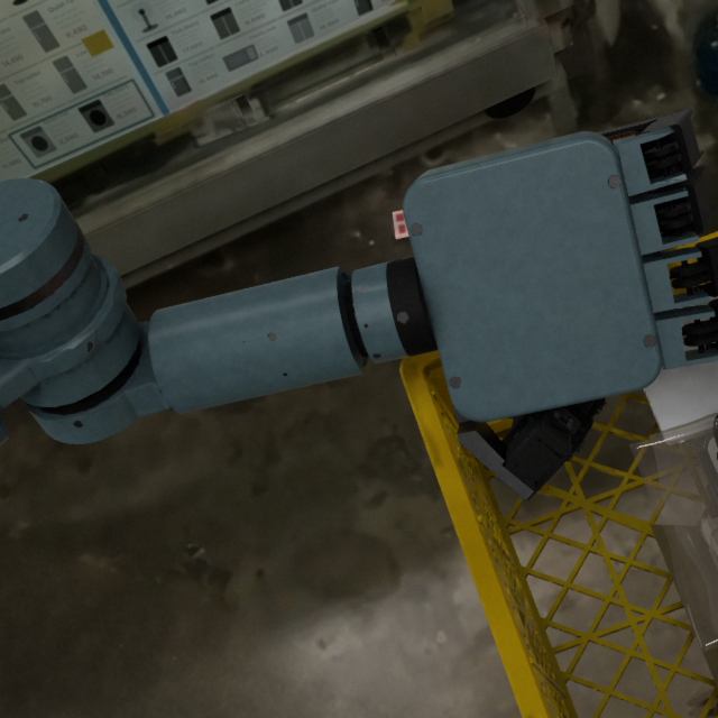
The image puts the yellow plastic crate at (530, 651) at a depth of 60.7 cm.
A straight line from pixel (546, 318) to the yellow plastic crate at (530, 651) would be 17.7 cm long.
The 3D distance between pixel (644, 220) and pixel (239, 388) comes to 18.5 cm.
The image puts pixel (644, 220) at a depth of 50.9 cm.
Pixel (239, 388) appears at a camera distance of 54.9 cm.
Pixel (601, 247) is at a depth of 51.3 cm.
